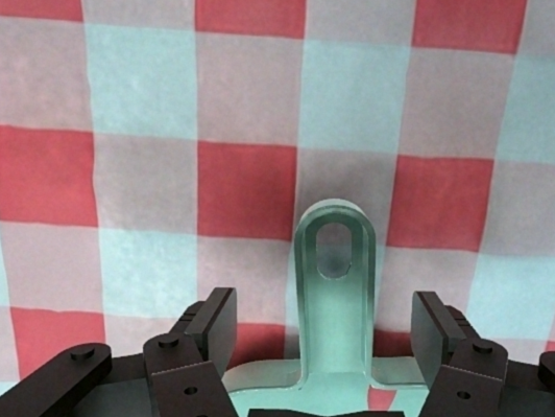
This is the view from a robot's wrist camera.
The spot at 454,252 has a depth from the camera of 18.0 cm.
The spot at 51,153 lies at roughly 18.5 cm from the camera.
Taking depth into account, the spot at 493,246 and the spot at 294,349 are 9.9 cm apart.
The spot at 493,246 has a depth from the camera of 17.4 cm.
